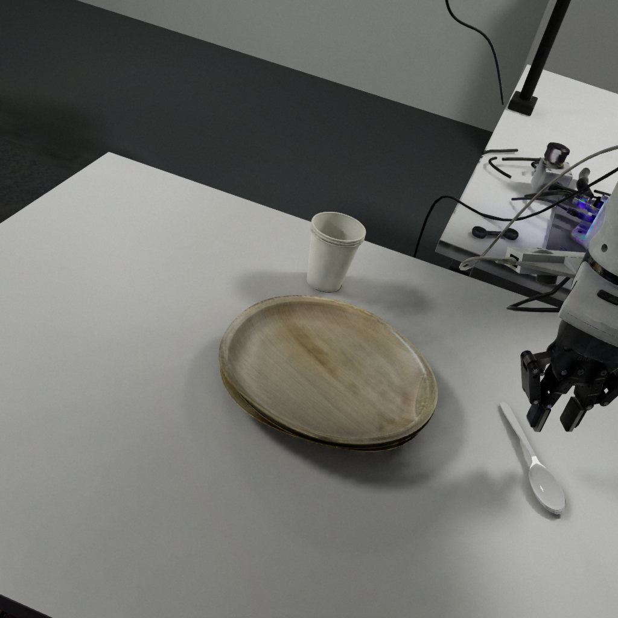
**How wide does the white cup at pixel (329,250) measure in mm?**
65mm, roughly.

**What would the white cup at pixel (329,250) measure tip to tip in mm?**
Roughly 114mm at its longest.

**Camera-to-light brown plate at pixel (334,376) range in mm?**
Somewhere near 849mm.

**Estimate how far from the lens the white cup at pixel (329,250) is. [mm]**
Depth: 961mm.

